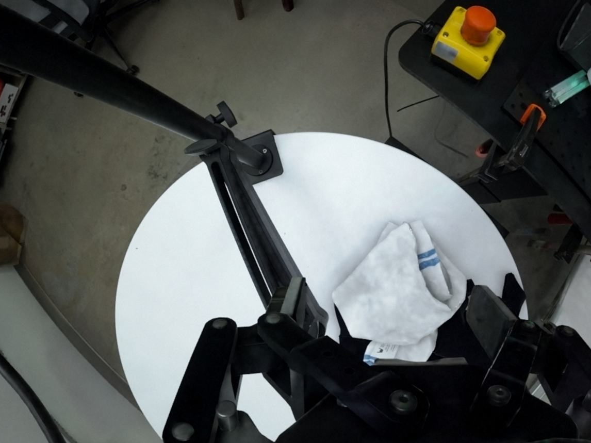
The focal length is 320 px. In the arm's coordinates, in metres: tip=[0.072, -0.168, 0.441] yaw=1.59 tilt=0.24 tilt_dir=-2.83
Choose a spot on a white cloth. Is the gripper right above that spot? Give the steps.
White cloth: at (411, 278)
Going straight down, the gripper lands at: (365, 237)
Offset right in the image ≈ 0.071 m
Offset up in the image ≈ -0.051 m
Image right, in the arm's axes = (cos(yaw), sin(yaw)) = (cos(1.59), sin(1.59)) = (-0.019, 1.000)
Image up, in the arm's axes = (-sin(yaw), cos(yaw)) = (-1.000, -0.019)
Move = offset right * image right + offset up * image up = 0.071 * (-0.019, 1.000) + (-0.051) * (-1.000, -0.019) = (0.050, 0.072) m
Target = tip + move = (0.072, -0.168) + (0.050, 0.072) = (0.122, -0.096) m
Length of the move = sqrt(0.050^2 + 0.072^2) = 0.088 m
Lined up (within 0.02 m)? 0.088 >= 0.02, so no
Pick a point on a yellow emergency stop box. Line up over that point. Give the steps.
Yellow emergency stop box: at (476, 59)
Going straight down, the gripper lands at: (365, 237)
Offset right in the image ≈ 0.122 m
Offset up in the image ≈ 0.240 m
Image right, in the arm's axes = (cos(yaw), sin(yaw)) = (cos(1.59), sin(1.59)) = (-0.019, 1.000)
Image up, in the arm's axes = (-sin(yaw), cos(yaw)) = (-1.000, -0.019)
Move = offset right * image right + offset up * image up = 0.122 * (-0.019, 1.000) + 0.240 * (-1.000, -0.019) = (-0.242, 0.117) m
Target = tip + move = (0.072, -0.168) + (-0.242, 0.117) = (-0.170, -0.051) m
Length of the move = sqrt((-0.242)^2 + 0.117^2) = 0.269 m
Lined up to begin with (within 0.02 m)? 0.269 >= 0.02, so no
